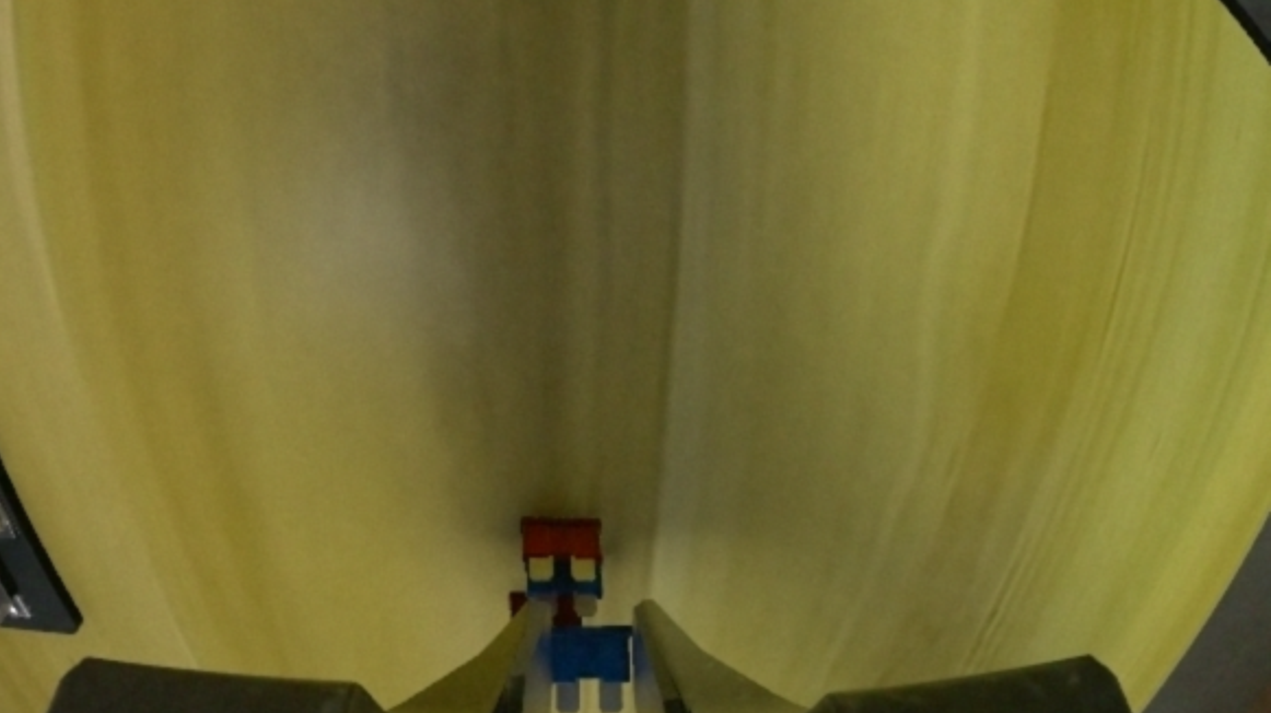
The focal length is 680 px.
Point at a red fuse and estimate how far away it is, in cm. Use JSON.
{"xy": [569, 532], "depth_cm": 15.9}
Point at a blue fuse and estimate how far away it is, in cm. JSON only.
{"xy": [589, 644], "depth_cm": 14.6}
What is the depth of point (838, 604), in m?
0.183
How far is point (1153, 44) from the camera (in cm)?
9.9
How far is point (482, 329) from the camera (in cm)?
13.6
